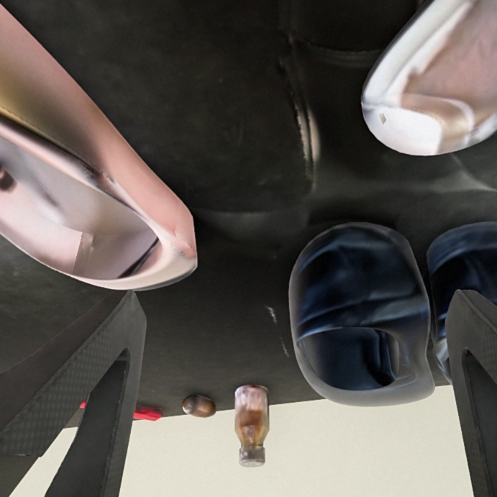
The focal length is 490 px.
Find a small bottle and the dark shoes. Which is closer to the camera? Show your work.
Small bottle: at (258, 429), depth ~ 50.3 cm
Dark shoes: at (380, 348), depth ~ 40.7 cm
Compare the depths: 40.7 < 50.3
Answer: dark shoes
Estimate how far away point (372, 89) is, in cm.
22.3
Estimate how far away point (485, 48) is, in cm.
21.1
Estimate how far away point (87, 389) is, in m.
0.093
